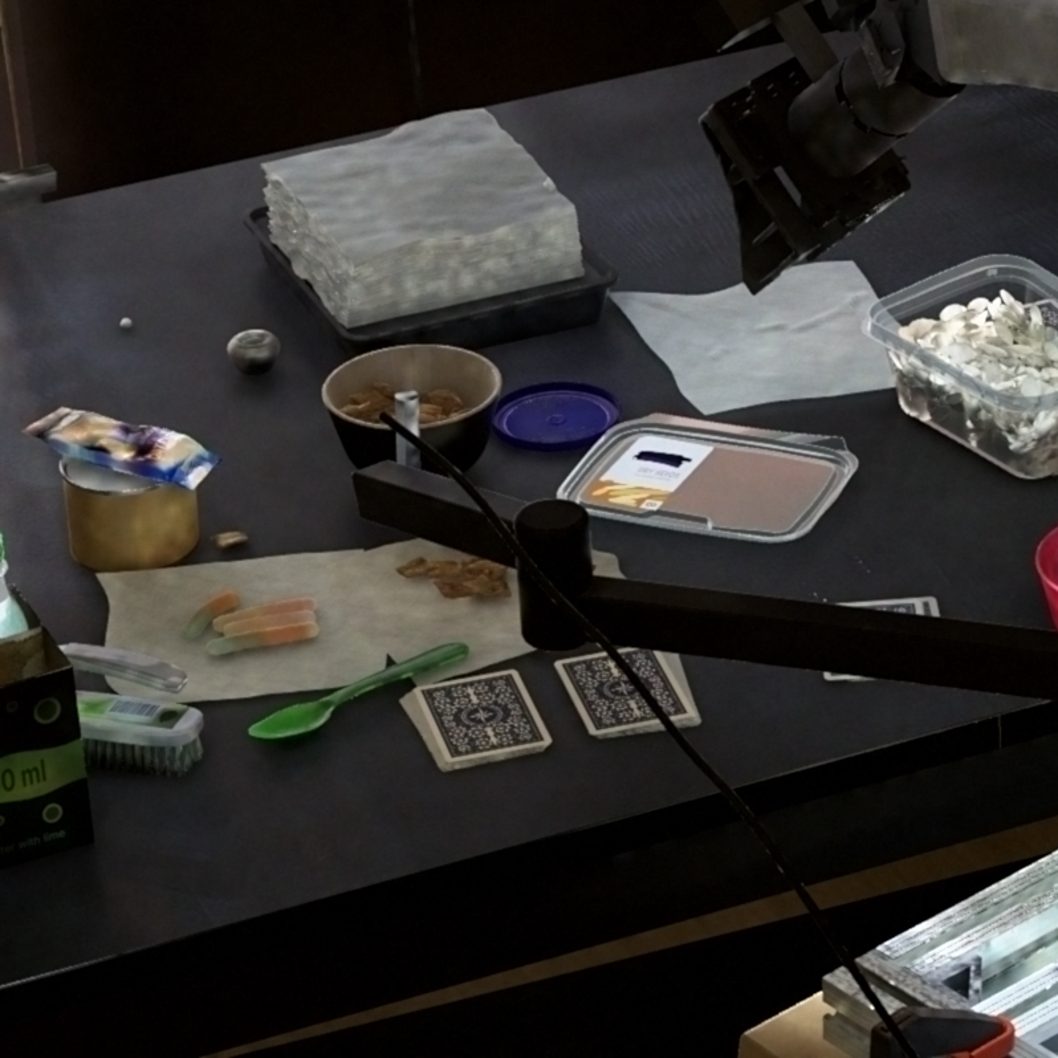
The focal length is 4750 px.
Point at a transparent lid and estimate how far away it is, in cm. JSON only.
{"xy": [755, 507], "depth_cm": 297.7}
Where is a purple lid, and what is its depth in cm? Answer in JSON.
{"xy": [574, 415], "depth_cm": 310.3}
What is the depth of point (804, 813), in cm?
275.9
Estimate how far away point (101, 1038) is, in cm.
262.6
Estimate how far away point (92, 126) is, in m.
4.014
